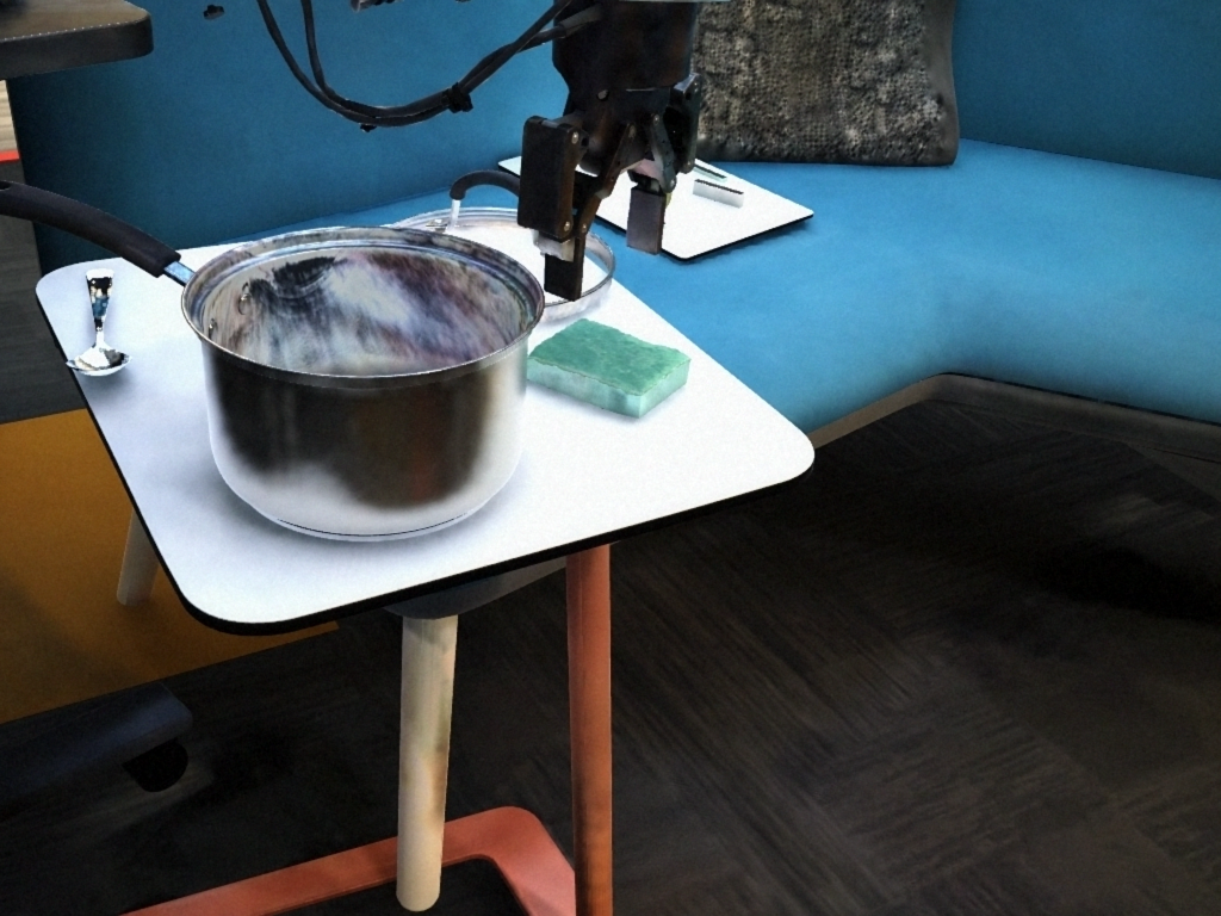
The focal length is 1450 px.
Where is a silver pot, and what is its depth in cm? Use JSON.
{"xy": [328, 371], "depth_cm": 81.7}
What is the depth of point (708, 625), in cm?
169.2
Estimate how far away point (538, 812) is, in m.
1.42
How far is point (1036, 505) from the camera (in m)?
1.97
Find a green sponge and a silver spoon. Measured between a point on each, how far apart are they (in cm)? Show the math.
Green sponge: at (609, 371), depth ≈ 84.0 cm
Silver spoon: at (106, 357), depth ≈ 84.5 cm
Gap in the image plane ≈ 29.4 cm
Depth gap = 84.5 - 84.0 = 0.5 cm
Total distance = √(gap in the image plane² + depth gap²) = √(29.4² + 0.5²) = 29.4 cm
